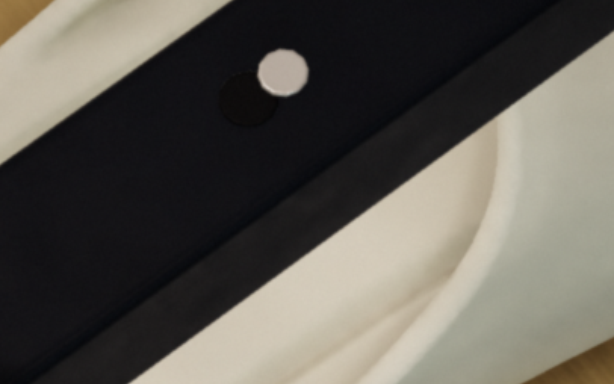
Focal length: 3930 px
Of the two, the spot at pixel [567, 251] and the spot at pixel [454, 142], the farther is the spot at pixel [567, 251].
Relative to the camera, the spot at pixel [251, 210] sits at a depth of 44.9 cm.
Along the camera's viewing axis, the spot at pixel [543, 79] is 47.6 cm out.
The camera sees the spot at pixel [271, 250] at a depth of 46.1 cm.
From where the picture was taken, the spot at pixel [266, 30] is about 45.6 cm away.
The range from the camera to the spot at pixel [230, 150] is 45.1 cm.
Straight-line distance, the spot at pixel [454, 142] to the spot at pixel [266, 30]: 3.1 cm.
